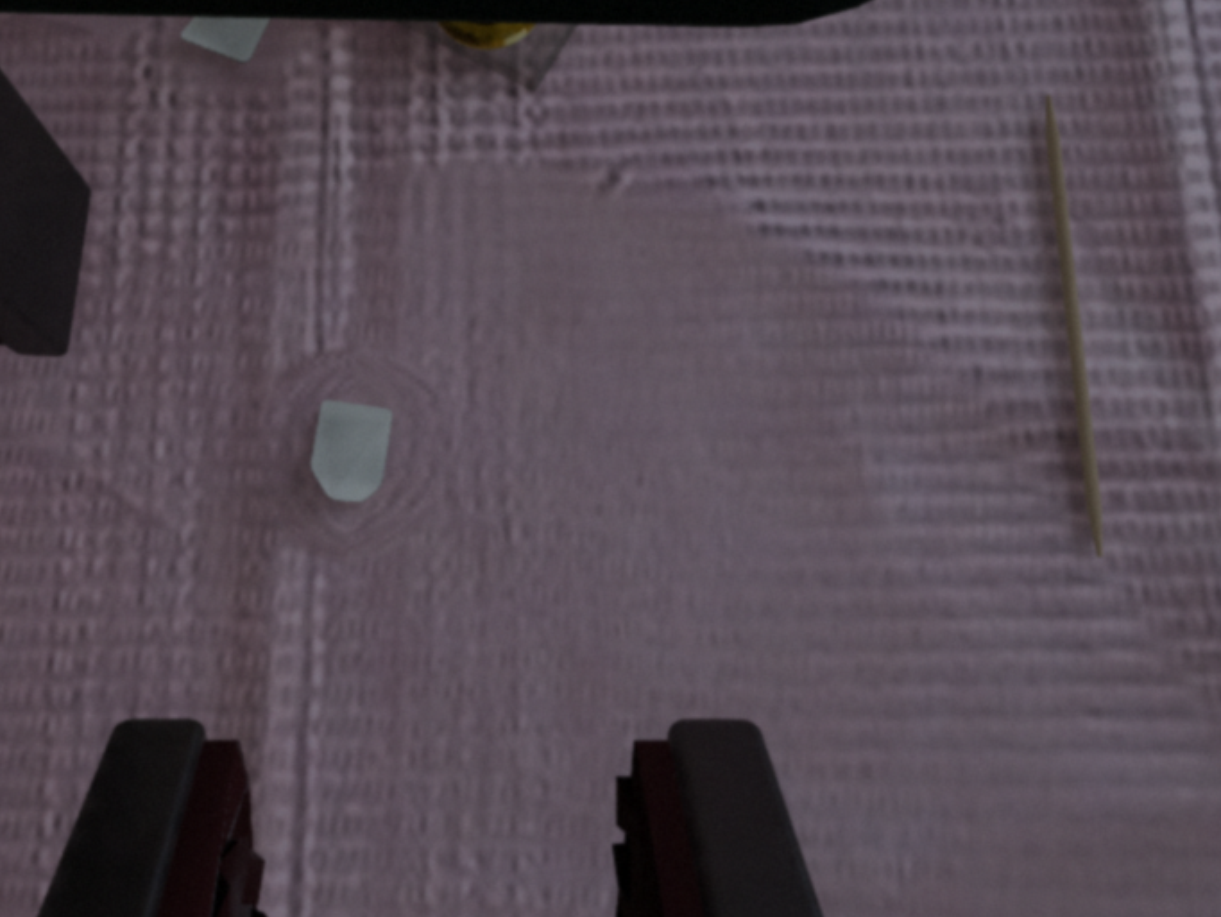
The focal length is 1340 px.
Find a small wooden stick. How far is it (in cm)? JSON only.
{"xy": [1066, 269], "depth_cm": 17.2}
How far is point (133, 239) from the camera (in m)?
0.182
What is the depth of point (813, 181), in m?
0.179
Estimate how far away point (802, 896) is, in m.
0.067
